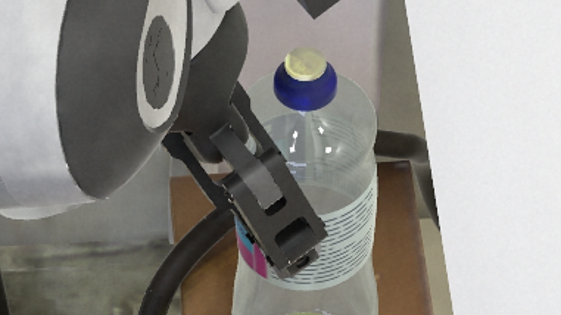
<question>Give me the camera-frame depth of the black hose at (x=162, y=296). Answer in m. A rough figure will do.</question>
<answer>1.7 meters</answer>
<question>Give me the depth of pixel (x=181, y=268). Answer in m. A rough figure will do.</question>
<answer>1.7 meters</answer>
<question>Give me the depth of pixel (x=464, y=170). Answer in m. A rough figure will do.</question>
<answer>0.9 meters</answer>
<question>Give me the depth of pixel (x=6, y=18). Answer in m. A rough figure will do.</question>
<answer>1.3 meters</answer>
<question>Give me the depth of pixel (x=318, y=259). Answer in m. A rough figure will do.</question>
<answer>1.6 meters</answer>
